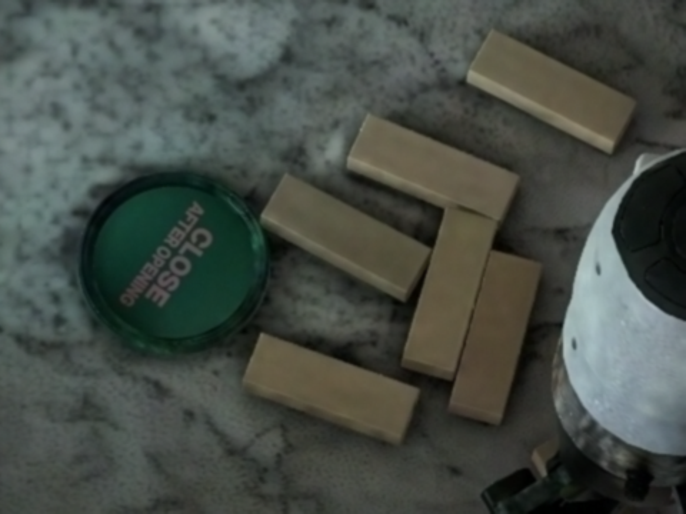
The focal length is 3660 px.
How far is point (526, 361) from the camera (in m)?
1.642
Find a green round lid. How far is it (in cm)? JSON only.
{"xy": [182, 300], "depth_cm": 164.5}
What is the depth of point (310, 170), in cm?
167.2
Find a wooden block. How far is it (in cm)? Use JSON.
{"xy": [272, 379], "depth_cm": 162.2}
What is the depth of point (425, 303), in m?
1.635
